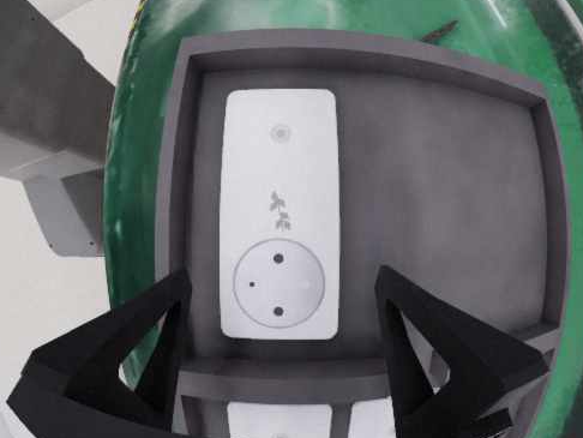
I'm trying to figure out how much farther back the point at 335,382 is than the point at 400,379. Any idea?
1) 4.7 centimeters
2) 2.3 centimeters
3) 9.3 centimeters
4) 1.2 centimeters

1)

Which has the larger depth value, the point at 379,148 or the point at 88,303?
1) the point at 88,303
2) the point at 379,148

1)

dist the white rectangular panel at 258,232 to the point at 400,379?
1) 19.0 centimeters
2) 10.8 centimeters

2)

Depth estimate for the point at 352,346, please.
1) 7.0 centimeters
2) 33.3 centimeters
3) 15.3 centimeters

3)

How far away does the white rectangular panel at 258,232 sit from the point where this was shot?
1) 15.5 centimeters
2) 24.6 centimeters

1)

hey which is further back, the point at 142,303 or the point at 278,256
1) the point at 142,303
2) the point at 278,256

2)

